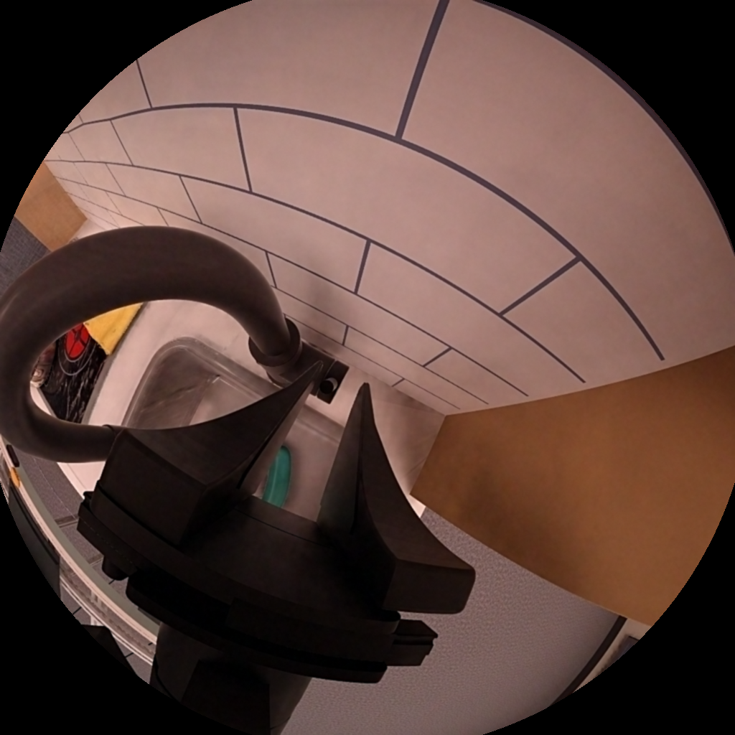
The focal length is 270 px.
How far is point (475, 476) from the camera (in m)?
0.134
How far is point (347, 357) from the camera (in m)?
0.209
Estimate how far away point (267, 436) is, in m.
0.074
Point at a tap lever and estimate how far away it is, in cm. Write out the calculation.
Location: (339, 372)
Endpoints: (322, 400), (342, 363)
Size in the image = sqrt((342 - 322)**2 + (400 - 363)**2) = 42 px
Physical size ~ 2.8 cm
Depth = focal length * physical size / size in the image = 270 * 2.8 / 42 = 18.0 cm
